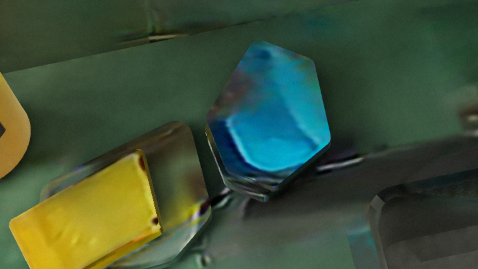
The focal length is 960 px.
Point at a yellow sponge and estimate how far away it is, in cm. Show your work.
Position in the image: (105, 210)
Opposite edges: (26, 261), (153, 188)
Apparent size = sqrt((153 - 26)^2 + (261 - 188)^2) = 146 px
True size ≈ 11.8 cm
Depth = focal length * true size / apparent size = 960 * 11.8 / 146 = 77.6 cm
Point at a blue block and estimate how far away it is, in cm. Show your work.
Position in the image: (278, 125)
Opposite edges: (231, 189), (312, 60)
Apparent size = sqrt((312 - 231)^2 + (189 - 60)^2) = 152 px
True size ≈ 13.1 cm
Depth = focal length * true size / apparent size = 960 * 13.1 / 152 = 82.7 cm
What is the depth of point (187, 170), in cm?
82.2
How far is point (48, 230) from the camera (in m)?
0.787
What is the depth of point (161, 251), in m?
0.796
